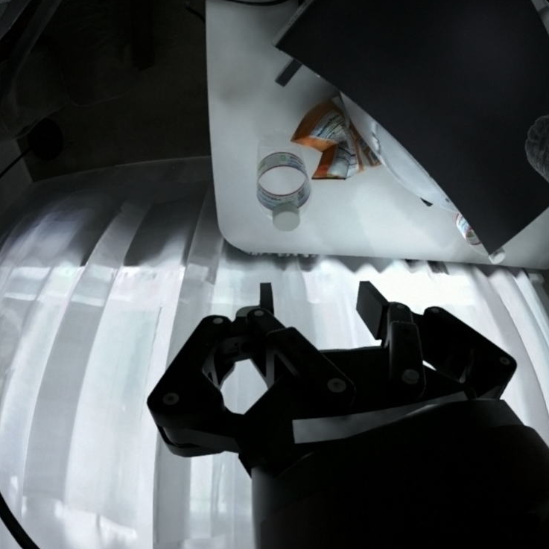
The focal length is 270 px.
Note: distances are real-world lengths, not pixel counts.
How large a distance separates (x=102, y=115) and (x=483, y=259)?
1.552 metres

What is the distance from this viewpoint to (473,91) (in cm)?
13.4

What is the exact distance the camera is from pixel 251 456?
0.059 m

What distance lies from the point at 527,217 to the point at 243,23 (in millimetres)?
435

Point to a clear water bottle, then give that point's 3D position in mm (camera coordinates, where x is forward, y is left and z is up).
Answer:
(285,168), at (266, -12, 111)

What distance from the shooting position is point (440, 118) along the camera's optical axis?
6.23 inches

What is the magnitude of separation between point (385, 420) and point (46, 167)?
1.729 metres

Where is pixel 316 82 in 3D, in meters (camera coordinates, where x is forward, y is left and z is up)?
(0.303, -0.058, 0.267)

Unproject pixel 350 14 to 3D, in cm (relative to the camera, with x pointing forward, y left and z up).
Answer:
(10.7, -4.8, 16.3)

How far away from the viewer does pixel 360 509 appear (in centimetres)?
2.6

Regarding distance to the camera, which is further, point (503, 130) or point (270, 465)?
point (503, 130)

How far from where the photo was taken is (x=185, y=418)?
0.219 feet

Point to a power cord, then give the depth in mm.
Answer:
[270,3], 199 mm

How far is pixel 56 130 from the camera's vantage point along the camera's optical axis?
2.834 ft

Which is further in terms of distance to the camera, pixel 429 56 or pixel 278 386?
pixel 429 56

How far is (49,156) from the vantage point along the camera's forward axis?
958 mm

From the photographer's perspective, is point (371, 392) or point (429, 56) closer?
point (371, 392)

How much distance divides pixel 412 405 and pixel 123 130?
1355 millimetres

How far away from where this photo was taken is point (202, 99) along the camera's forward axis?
912mm
